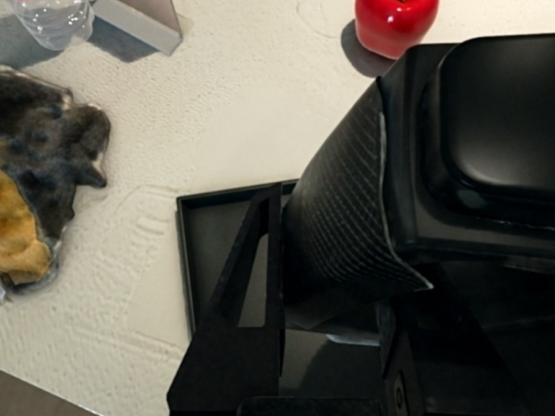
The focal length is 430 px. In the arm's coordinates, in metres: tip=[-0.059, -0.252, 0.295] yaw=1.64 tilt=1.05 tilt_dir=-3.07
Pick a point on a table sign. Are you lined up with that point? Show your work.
Table sign: pixel (149, 17)
Going straight down, the gripper lands at: (296, 314)
Gap right in the image ~ -0.146 m
Gap up in the image ~ 0.288 m
Image right, in the arm's axes = (cos(yaw), sin(yaw)) = (cos(1.64), sin(1.64)) = (-0.069, 0.998)
Image up, in the arm's axes = (-sin(yaw), cos(yaw)) = (-0.998, -0.069)
Move = gap right * image right + gap up * image up = -0.146 * (-0.069, 0.998) + 0.288 * (-0.998, -0.069) = (-0.277, -0.166) m
Goal = tip + move = (-0.059, -0.252) + (-0.277, -0.166) = (-0.336, -0.418) m
Distance to move = sqrt((-0.277)**2 + (-0.166)**2) = 0.323 m
Lined up (within 0.02 m)? 0.323 >= 0.02, so no
